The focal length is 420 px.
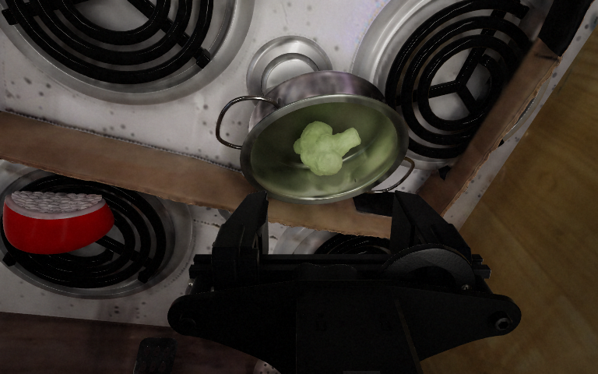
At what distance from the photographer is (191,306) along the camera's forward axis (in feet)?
0.403

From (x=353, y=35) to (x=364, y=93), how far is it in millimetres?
48

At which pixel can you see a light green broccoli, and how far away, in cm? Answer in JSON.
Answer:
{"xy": [328, 149], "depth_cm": 24.0}

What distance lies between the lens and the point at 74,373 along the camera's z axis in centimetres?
29.8

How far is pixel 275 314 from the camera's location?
124 millimetres

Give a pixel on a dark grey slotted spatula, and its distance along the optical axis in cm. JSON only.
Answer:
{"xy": [161, 359], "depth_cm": 30.4}

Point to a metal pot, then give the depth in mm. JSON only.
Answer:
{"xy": [340, 98], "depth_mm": 202}

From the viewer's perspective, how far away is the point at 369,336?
102 mm

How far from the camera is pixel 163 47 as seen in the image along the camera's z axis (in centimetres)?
21.3

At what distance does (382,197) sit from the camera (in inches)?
12.07

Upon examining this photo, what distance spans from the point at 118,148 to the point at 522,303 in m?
0.270

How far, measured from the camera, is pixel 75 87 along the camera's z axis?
0.226m

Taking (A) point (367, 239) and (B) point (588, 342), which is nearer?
(B) point (588, 342)

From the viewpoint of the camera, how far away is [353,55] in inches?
9.83

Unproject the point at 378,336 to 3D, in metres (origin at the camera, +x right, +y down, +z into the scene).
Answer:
(0.019, 0.036, 0.102)

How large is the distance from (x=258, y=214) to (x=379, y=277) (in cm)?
5.2

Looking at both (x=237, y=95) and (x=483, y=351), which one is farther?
(x=483, y=351)

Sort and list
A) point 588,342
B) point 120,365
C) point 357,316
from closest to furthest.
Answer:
point 357,316 < point 588,342 < point 120,365

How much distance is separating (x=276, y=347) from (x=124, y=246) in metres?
0.187

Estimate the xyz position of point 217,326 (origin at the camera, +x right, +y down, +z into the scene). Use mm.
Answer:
(-24, 41, 126)
